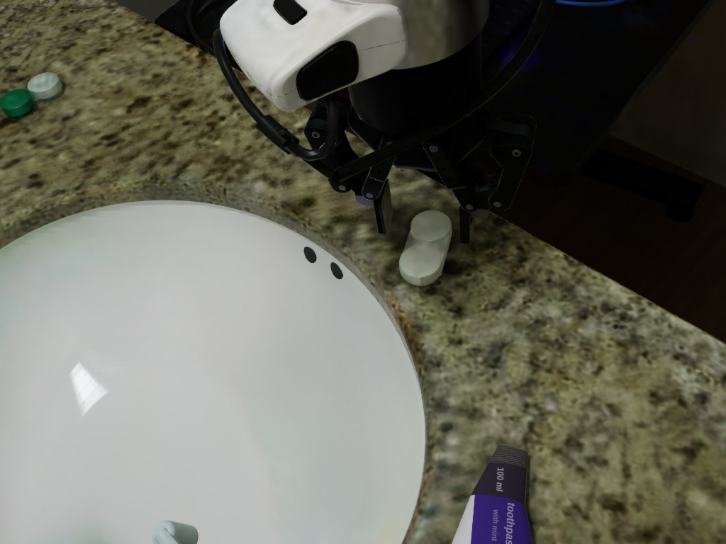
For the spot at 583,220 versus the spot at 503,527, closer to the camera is the spot at 503,527.
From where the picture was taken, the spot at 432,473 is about 439 millimeters away.
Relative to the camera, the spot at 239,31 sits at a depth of 349 millimeters.
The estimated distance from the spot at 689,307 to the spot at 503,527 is 1244 millimeters.
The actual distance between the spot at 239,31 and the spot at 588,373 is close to 292 millimeters.
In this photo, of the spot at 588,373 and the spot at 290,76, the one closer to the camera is the spot at 290,76.
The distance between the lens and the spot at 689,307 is 1495 millimeters.
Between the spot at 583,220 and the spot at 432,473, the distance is 1328 millimeters.
